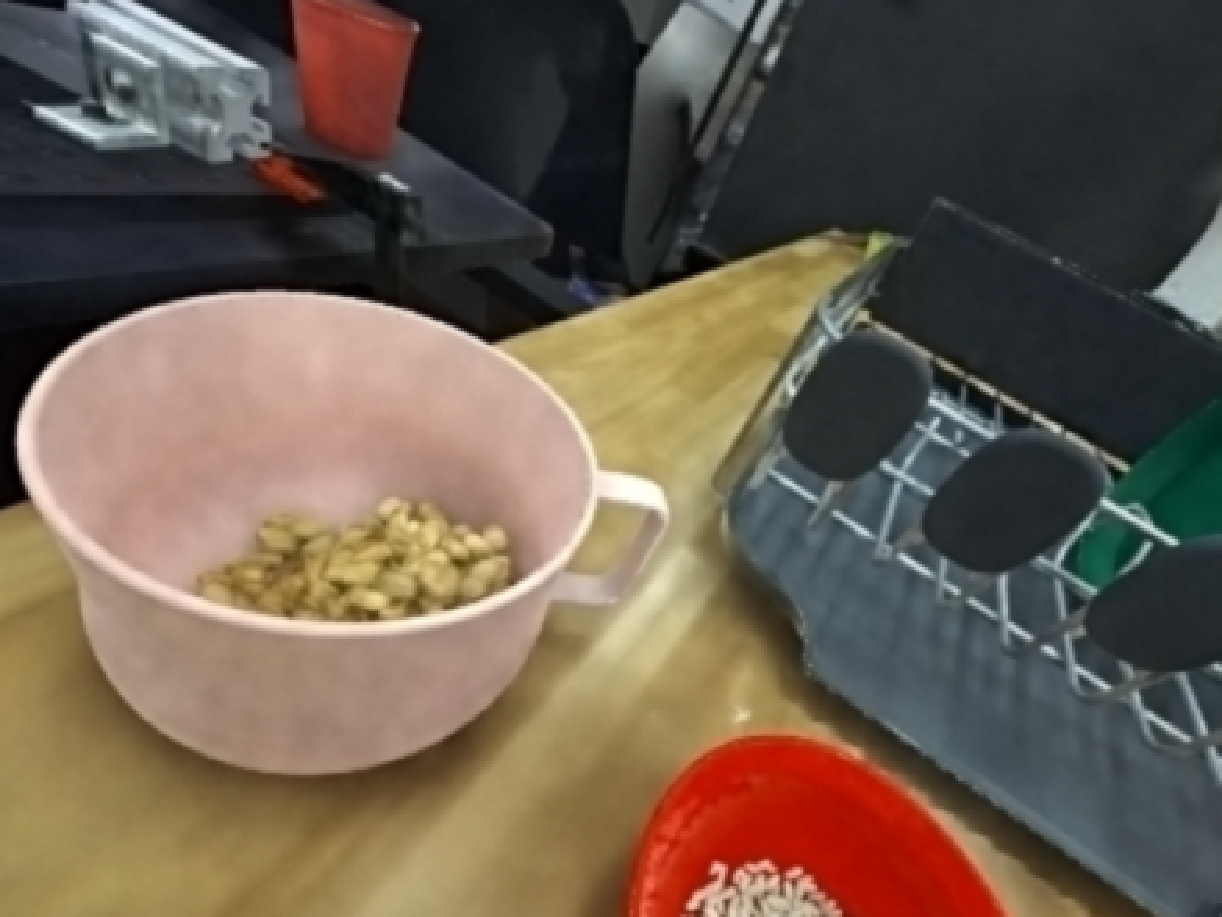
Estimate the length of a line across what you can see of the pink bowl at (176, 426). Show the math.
Real size ≈ 13.6 cm
Opposite edges: (155, 306), (486, 707)
Apparent size = sqrt((486 - 155)^2 + (707 - 306)^2) = 520 px
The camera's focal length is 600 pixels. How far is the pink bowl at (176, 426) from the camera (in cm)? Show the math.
Depth = focal length * real size / apparent size = 600 * 13.6 / 520 = 15.7 cm
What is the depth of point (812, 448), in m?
0.222
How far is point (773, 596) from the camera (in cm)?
26.2
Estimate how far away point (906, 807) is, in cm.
17.5
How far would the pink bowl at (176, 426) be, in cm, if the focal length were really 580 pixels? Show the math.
Depth = focal length * real size / apparent size = 580 * 13.6 / 520 = 15.2 cm
